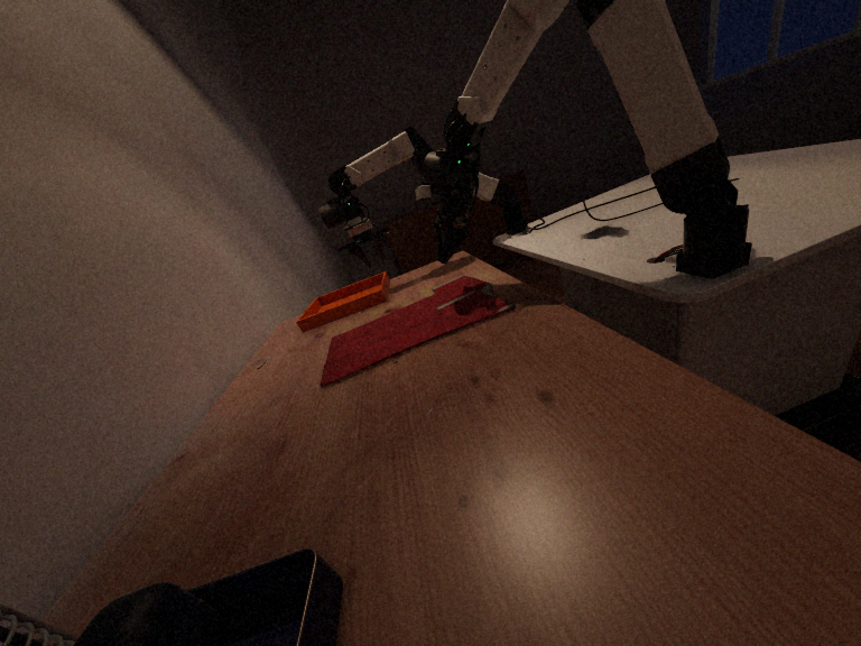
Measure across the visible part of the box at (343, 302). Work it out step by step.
Actual size ≈ 30.3 cm
Edges: (297, 320), (389, 285)
Size in the image = sqrt((389 - 297)^2 + (320 - 285)^2) = 98 px
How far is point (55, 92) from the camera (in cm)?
59.0
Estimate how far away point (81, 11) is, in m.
0.754
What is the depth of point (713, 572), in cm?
17.2
